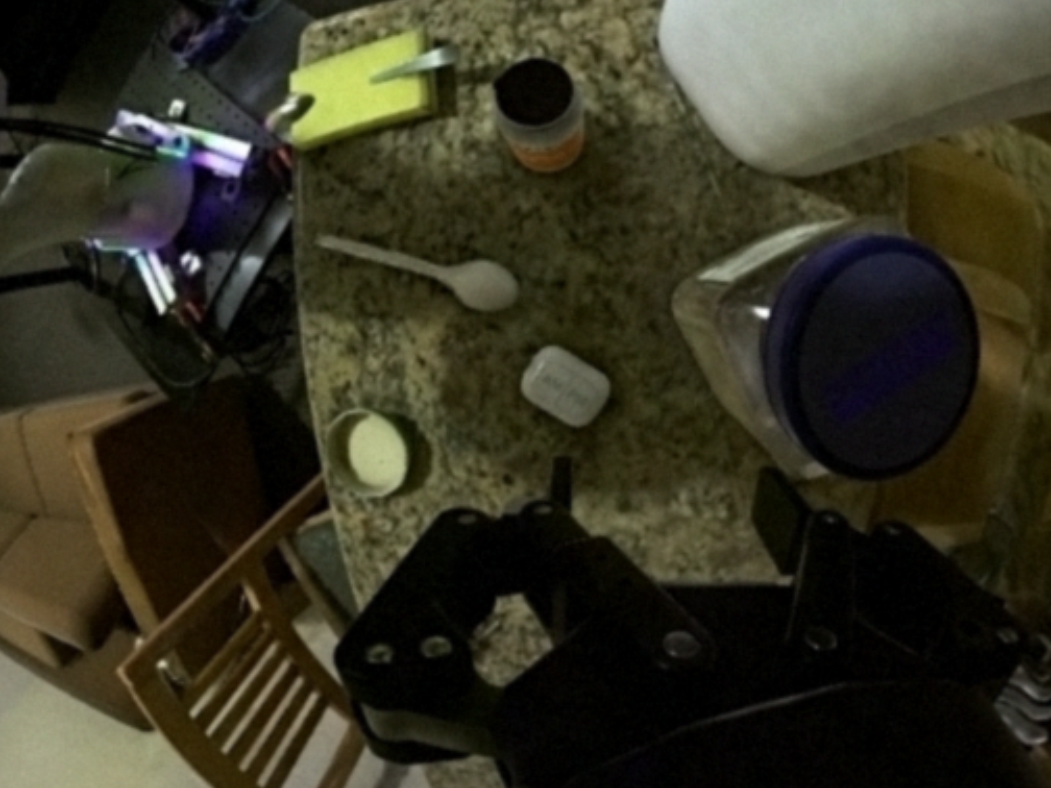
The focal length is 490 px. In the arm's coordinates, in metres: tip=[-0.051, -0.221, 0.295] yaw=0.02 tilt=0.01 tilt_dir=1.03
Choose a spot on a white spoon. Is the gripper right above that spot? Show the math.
White spoon: at (468, 286)
Where the gripper would land: (621, 370)
Error right in the picture ≈ -0.112 m
Error up in the picture ≈ 0.059 m
Picture right, in the arm's axes = (cos(yaw), sin(yaw)) = (cos(0.02), sin(0.02)) = (1.000, 0.020)
Picture up, in the arm's axes = (-sin(yaw), cos(yaw)) = (-0.020, 1.000)
Move = error right × picture right + error up × picture up = -0.112 × (1.000, 0.020) + 0.059 × (-0.020, 1.000) = (-0.113, 0.057) m
Target = tip + move = (-0.051, -0.221) + (-0.113, 0.057) = (-0.164, -0.164) m
Length of the move = √((-0.113)² + 0.057²) = 0.127 m
Lined up (within 0.02 m)? 0.127 ≥ 0.02, so no
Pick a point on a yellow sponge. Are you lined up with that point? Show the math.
Yellow sponge: at (357, 109)
Where the gripper would land: (621, 370)
Error right in the picture ≈ -0.200 m
Error up in the picture ≈ 0.198 m
Picture right, in the arm's axes = (cos(yaw), sin(yaw)) = (cos(0.02), sin(0.02)) = (1.000, 0.020)
Picture up, in the arm's axes = (-sin(yaw), cos(yaw)) = (-0.020, 1.000)
Move = error right × picture right + error up × picture up = -0.200 × (1.000, 0.020) + 0.198 × (-0.020, 1.000) = (-0.204, 0.194) m
Target = tip + move = (-0.051, -0.221) + (-0.204, 0.194) = (-0.255, -0.027) m
Length of the move = √((-0.204)² + 0.194²) = 0.282 m
Lined up (within 0.02 m)? 0.282 ≥ 0.02, so no
